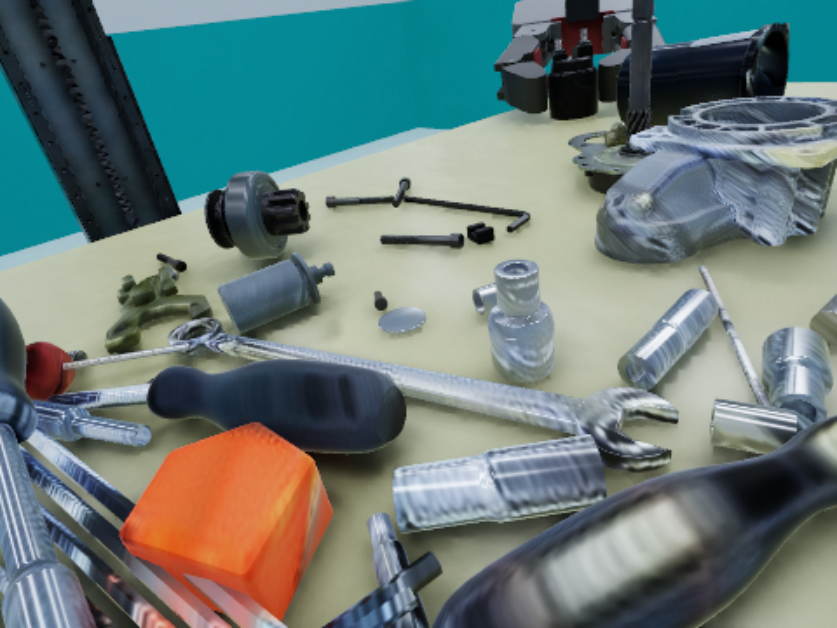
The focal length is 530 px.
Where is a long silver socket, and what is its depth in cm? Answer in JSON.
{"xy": [558, 489], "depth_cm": 12.3}
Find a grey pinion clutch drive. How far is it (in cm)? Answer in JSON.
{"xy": [258, 210], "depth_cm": 28.9}
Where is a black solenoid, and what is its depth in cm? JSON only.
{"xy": [564, 81], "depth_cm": 53.8}
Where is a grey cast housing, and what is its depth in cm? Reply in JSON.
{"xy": [701, 166], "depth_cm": 23.8}
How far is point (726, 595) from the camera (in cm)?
9.7
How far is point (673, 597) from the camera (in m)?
0.092
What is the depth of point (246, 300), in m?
0.224
